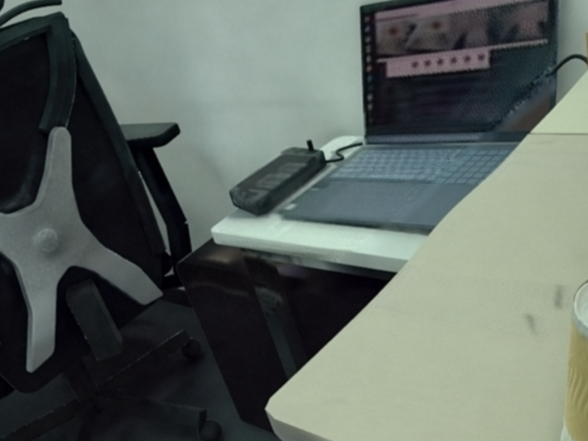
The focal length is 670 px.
How far is the power pack seen at (270, 195) from where the picture was taken? Answer in a sentence. From the look of it, the power pack seen at (270, 195) is 108.0cm from the camera.
Could you figure out which of the point at (392, 248) and the laptop seen at (468, 92) is farther away? Answer in a sentence. Looking at the point at (392, 248) and the laptop seen at (468, 92), the one further back is the laptop seen at (468, 92).
Relative to the camera, is the point at (102, 325) farther off than the point at (413, 34)? Yes
Identify the one closer to the camera: the point at (545, 95) or the office chair seen at (37, 282). Answer in a sentence. When the point at (545, 95) and the office chair seen at (37, 282) are compared by distance to the camera, the closer is the point at (545, 95).
How far away does the point at (190, 291) sit from the point where this was shot? Answer in a sentence. Relative to the camera, the point at (190, 291) sits at a depth of 135.7cm.
How far from the office chair seen at (37, 282) is the point at (94, 56)? Answer in a sentence. The direct distance between the point at (94, 56) and the office chair seen at (37, 282) works out to 76.7cm.
Identify the one closer to the camera: the point at (30, 365) or the point at (94, 56). Answer in a sentence. For the point at (30, 365) versus the point at (94, 56), closer to the camera is the point at (30, 365).
